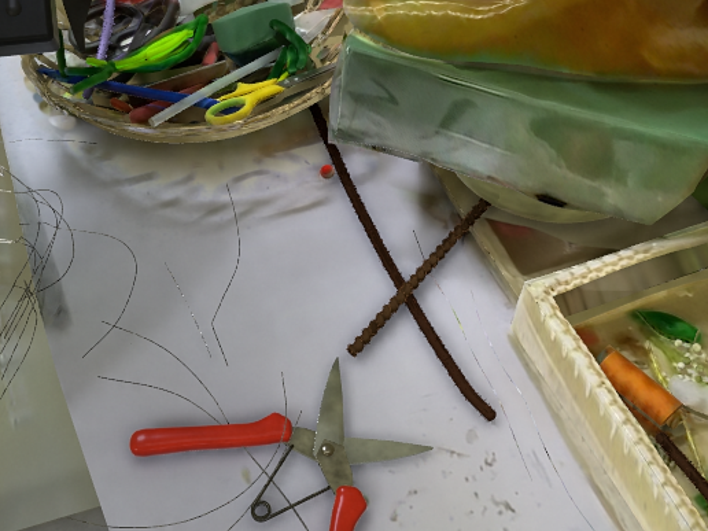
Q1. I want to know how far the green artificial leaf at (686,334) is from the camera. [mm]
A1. around 603 mm

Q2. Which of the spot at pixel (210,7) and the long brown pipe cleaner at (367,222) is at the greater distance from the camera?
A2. the spot at pixel (210,7)

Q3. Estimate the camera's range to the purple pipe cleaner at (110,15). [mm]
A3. around 717 mm

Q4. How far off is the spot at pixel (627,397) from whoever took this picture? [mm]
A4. around 570 mm

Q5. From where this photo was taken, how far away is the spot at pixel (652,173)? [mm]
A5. around 552 mm

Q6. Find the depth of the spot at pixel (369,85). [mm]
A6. around 542 mm

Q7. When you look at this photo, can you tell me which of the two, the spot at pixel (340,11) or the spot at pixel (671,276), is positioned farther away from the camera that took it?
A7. the spot at pixel (340,11)

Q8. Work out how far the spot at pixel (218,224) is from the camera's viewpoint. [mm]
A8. around 653 mm

